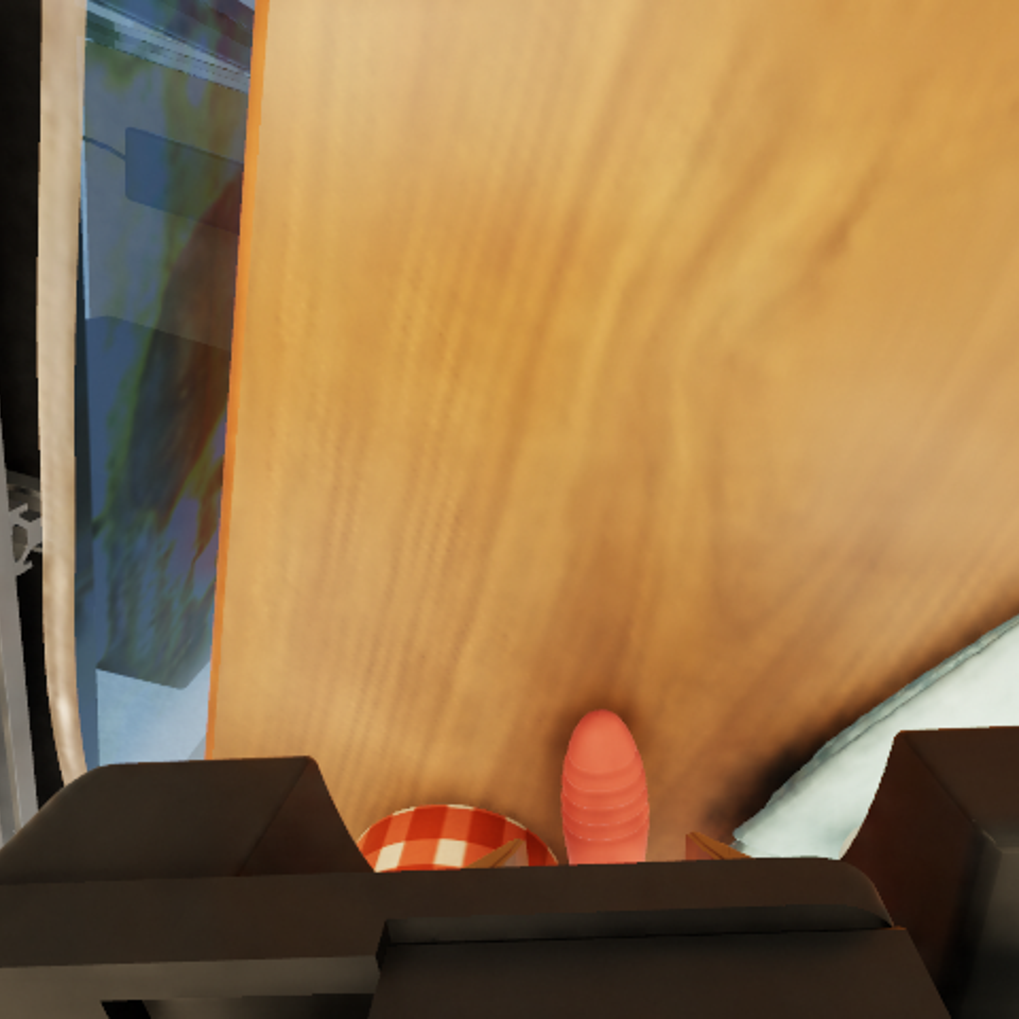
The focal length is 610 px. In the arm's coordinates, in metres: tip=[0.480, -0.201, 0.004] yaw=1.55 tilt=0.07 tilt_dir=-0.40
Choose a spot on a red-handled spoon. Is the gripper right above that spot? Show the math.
Red-handled spoon: pixel (597, 741)
Going straight down, the gripper lands at: (605, 824)
Gap right in the picture ≈ 0.000 m
Gap up in the picture ≈ 0.020 m
Picture right, in the arm's axes = (cos(yaw), sin(yaw)) = (cos(1.55), sin(1.55)) = (0.021, 1.000)
Picture up, in the arm's axes = (-sin(yaw), cos(yaw)) = (-1.000, 0.021)
Move = gap right × picture right + gap up × picture up = 0.000 × (0.021, 1.000) + 0.020 × (-1.000, 0.021) = (-0.020, 0.000) m
Goal = tip + move = (0.480, -0.201) + (-0.020, 0.000) = (0.460, -0.201) m
Distance to move = √((-0.020)² + 0.000²) = 0.02000 m
Lined up (within 0.02 m)? 0.02000 ≥ 0.02, so no
